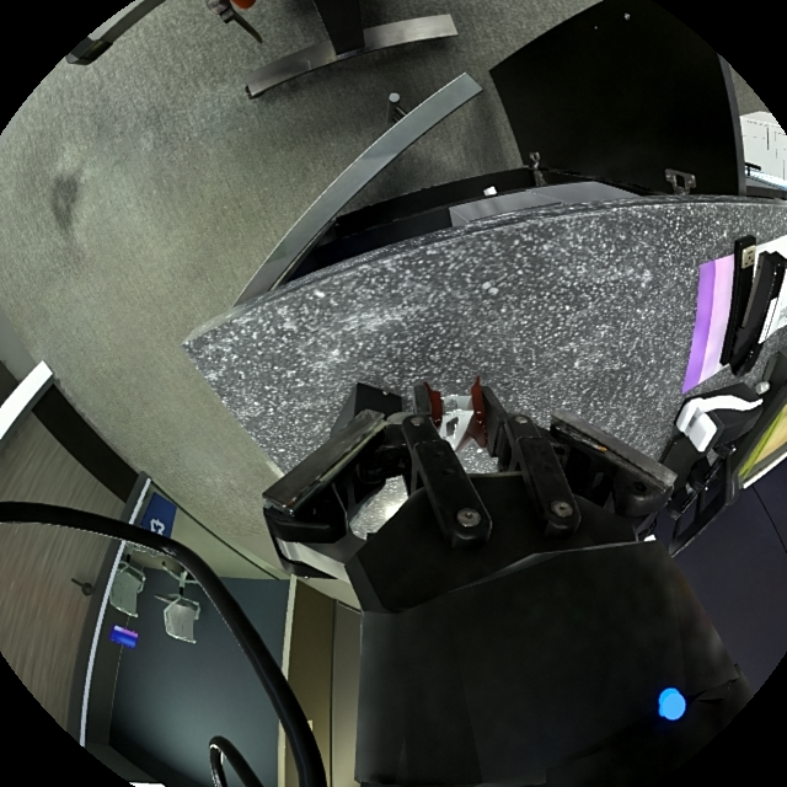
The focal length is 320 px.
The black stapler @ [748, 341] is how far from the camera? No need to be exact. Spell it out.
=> Twenty centimetres.
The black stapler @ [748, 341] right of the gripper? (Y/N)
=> Y.
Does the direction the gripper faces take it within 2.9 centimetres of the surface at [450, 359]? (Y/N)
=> Y.
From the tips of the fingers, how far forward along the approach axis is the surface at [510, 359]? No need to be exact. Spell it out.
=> Nine centimetres.
